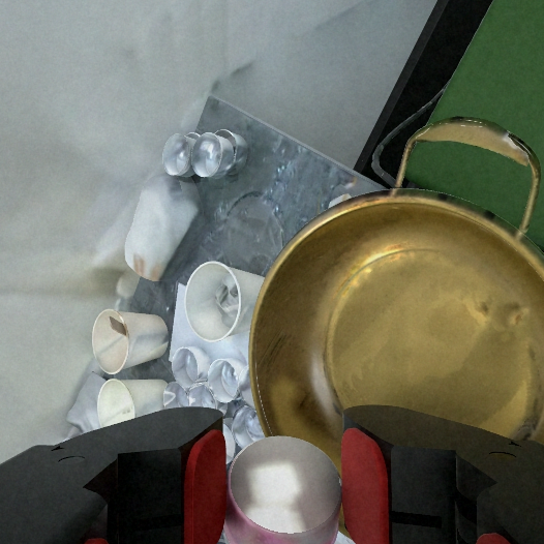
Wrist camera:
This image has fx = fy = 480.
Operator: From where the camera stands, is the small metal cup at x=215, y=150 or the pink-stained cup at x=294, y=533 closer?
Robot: the pink-stained cup
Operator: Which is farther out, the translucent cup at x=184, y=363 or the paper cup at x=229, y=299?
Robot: the translucent cup
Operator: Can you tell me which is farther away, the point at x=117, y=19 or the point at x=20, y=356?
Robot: the point at x=20, y=356
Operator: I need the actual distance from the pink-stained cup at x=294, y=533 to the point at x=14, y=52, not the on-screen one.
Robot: approximately 16.1 in
